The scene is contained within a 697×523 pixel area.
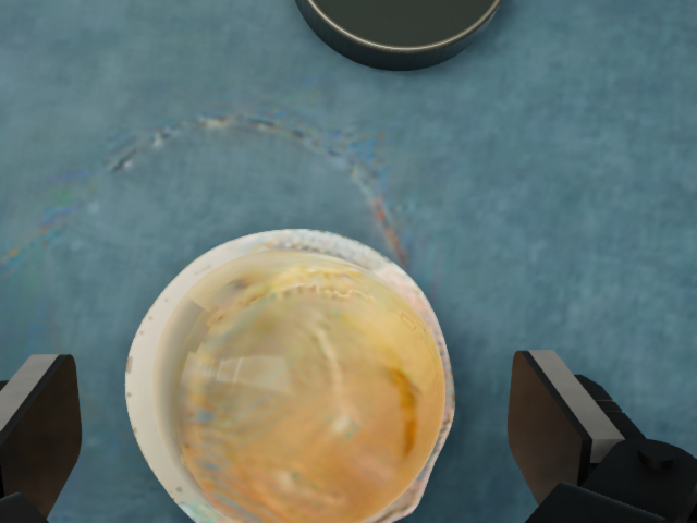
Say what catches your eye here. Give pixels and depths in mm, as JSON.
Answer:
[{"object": "jelly cup", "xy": [326, 381], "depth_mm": 165}]

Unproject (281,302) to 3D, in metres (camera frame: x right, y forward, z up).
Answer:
(-0.015, 0.167, -0.009)

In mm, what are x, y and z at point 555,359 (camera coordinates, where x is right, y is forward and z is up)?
(39, 141, -18)

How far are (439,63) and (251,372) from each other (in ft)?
0.391

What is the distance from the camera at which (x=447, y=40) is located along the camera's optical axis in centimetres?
21.5

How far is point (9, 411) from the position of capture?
118mm

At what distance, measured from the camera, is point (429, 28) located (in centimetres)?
21.5

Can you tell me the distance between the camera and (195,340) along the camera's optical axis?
0.544ft

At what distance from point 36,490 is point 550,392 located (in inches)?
3.41

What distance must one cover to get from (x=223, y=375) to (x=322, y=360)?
2.2cm

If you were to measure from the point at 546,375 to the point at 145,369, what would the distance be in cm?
12.3

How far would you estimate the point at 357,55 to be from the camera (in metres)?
0.223

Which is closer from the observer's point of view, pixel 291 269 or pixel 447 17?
pixel 291 269

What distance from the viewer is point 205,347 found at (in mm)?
164

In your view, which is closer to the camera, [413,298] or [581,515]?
[581,515]

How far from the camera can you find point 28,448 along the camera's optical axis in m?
0.119

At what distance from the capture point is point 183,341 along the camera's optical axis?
16.9cm
